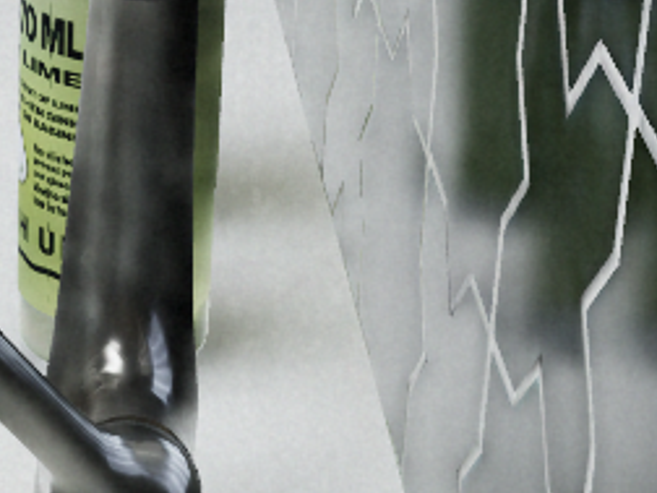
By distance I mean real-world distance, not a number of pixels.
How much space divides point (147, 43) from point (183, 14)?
1.2 cm

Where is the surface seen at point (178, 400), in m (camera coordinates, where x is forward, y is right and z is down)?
(0.683, -0.039, 0.040)

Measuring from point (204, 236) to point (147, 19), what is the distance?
180 millimetres

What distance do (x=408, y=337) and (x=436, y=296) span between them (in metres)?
0.05

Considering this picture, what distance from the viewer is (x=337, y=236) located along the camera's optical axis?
934 millimetres

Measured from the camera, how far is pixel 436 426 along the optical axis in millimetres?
727

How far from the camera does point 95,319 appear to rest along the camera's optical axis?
2.244 feet

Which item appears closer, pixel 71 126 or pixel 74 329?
pixel 74 329

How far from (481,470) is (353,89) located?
0.853 feet

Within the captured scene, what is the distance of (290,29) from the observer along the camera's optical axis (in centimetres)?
108.1

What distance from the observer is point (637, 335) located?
50.4cm

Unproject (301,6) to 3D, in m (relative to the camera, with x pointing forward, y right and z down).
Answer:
(1.046, -0.011, -0.094)

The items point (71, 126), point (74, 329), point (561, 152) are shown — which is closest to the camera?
point (561, 152)

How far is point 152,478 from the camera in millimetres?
624

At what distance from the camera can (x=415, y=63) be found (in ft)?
2.51

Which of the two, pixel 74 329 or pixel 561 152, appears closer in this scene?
pixel 561 152

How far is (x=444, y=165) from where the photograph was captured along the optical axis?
717mm

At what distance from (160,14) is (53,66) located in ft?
0.45

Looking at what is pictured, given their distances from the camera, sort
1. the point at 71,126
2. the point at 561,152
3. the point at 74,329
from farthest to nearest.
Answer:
1. the point at 71,126
2. the point at 74,329
3. the point at 561,152

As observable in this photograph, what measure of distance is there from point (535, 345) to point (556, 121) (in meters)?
0.05

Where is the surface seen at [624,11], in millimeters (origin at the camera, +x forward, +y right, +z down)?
(517, 57, -45)

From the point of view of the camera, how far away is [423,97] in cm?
75.2
